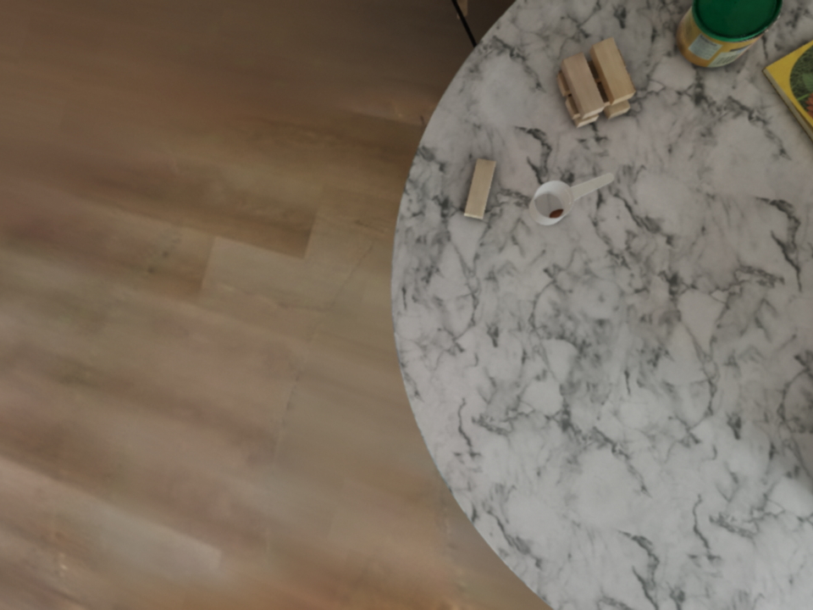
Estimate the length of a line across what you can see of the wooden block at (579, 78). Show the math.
True size ≈ 7.7 cm
Opposite edges: (570, 56), (594, 114)
Apparent size = sqrt((594 - 570)^2 + (114 - 56)^2) = 63 px
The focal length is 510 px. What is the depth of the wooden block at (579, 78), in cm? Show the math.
Distance = focal length * true size / apparent size = 510 * 7.7 / 63 = 62.3 cm
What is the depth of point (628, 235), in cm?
65.2
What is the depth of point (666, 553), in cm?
63.0
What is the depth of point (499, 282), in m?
0.684
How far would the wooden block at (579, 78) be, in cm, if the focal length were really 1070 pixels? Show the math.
Distance = focal length * true size / apparent size = 1070 * 7.7 / 63 = 130.8 cm
